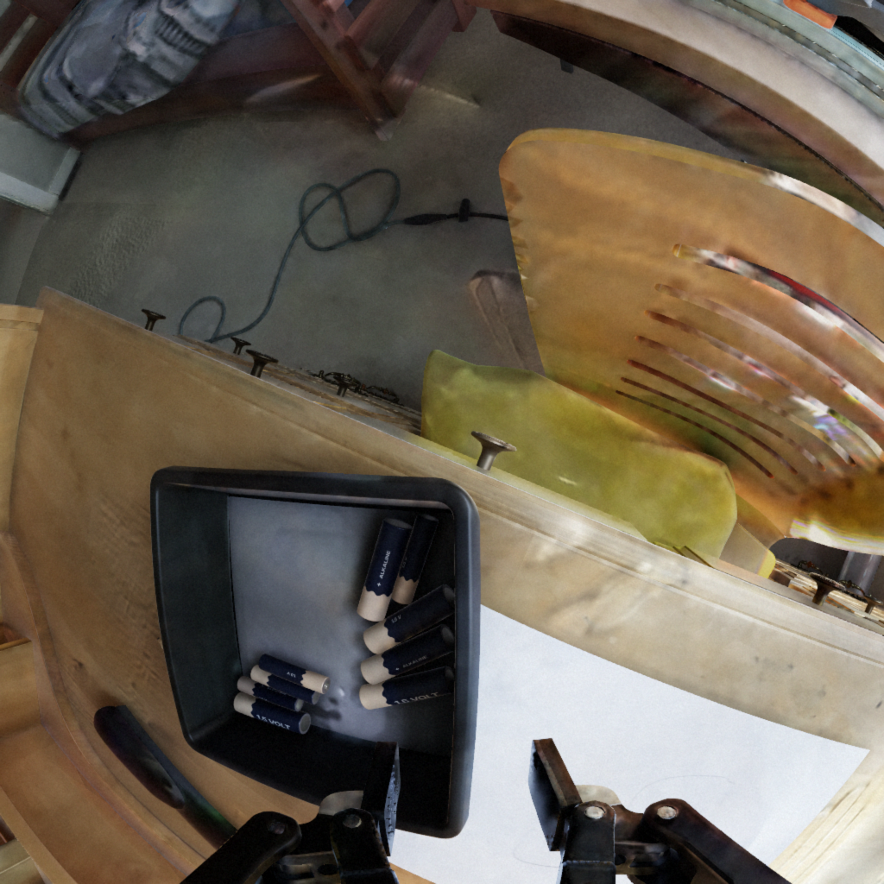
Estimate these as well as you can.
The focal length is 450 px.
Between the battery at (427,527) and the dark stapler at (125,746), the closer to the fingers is the battery.
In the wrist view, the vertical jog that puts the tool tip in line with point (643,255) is twenty-one centimetres up.
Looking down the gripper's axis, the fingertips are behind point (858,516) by thirteen centimetres.
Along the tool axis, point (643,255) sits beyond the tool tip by eight centimetres.
